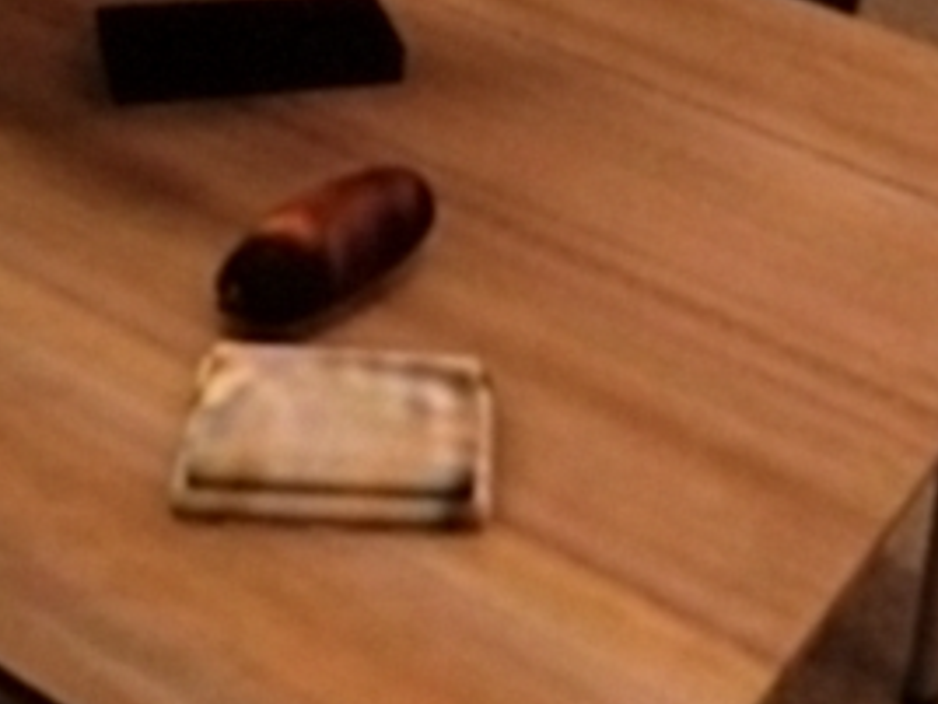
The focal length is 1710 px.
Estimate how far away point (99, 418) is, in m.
0.613
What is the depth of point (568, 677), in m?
0.541
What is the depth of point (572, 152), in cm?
80.7
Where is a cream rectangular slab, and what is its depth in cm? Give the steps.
Location: (365, 446)
Opposite edges: (185, 430), (489, 443)
Apparent size = sqrt((489 - 185)^2 + (443 - 430)^2) = 304 px
Physical size: about 10.5 cm
Distance from the camera = focal length * physical size / apparent size = 1710 * 10.5 / 304 = 59.1 cm
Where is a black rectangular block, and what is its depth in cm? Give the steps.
Location: (320, 26)
Opposite edges: (102, 56), (399, 38)
Apparent size = sqrt((399 - 102)^2 + (56 - 38)^2) = 298 px
Physical size: about 13.8 cm
Distance from the camera = focal length * physical size / apparent size = 1710 * 13.8 / 298 = 79.2 cm
